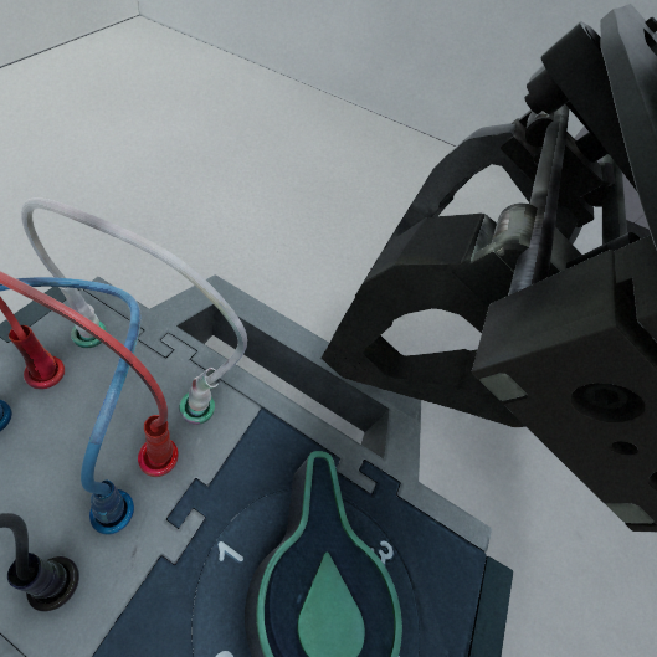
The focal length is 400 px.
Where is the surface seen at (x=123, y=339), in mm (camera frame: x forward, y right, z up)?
(162, -90, -5)

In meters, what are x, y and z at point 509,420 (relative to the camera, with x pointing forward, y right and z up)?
(0.106, 0.043, -0.022)

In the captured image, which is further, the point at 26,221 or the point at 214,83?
the point at 214,83

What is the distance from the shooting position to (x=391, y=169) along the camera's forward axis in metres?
0.475

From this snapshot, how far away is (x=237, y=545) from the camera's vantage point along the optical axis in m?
0.135

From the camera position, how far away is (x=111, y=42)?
47.2 centimetres

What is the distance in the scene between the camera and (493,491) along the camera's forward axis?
277 millimetres

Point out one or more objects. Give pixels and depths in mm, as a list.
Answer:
- red cable (78,319): 78 mm
- white cable (95,221): 84 mm

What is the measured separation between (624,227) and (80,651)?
18.4 cm

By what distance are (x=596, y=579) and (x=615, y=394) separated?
28.4cm

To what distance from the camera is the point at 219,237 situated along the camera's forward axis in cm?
33.2

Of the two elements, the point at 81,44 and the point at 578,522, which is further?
the point at 81,44

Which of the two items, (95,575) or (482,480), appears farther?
(482,480)

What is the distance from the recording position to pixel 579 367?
0.047 meters

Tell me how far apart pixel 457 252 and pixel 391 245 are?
0.076 ft

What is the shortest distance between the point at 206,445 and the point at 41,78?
48.2 centimetres

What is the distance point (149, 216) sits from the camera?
0.322m

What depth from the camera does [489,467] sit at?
286 millimetres
